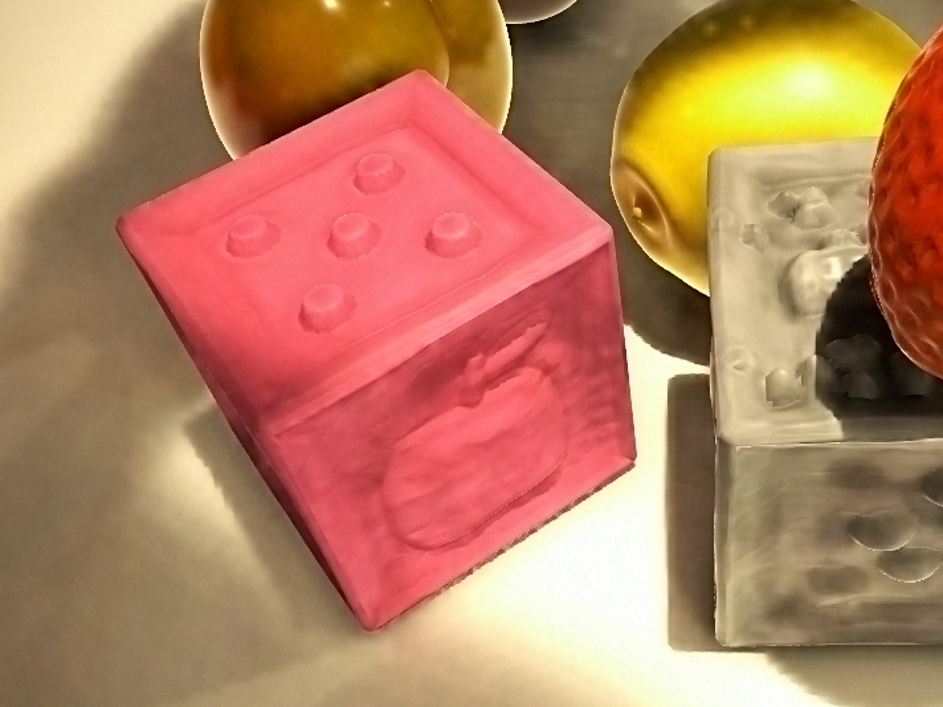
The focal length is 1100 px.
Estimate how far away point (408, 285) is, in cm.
15.1
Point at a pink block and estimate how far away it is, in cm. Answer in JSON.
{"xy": [404, 277], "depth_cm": 15.2}
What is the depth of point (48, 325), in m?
0.226
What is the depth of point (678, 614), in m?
0.173
